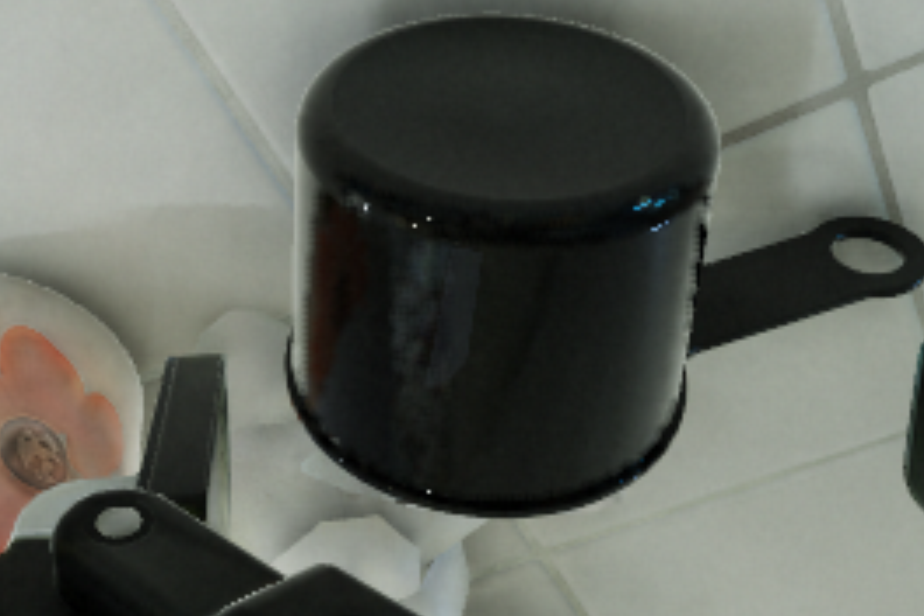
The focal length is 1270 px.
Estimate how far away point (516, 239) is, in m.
0.186
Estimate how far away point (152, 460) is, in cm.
13.0
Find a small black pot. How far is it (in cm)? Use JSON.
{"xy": [530, 341], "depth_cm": 19.7}
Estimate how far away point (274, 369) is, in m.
0.291
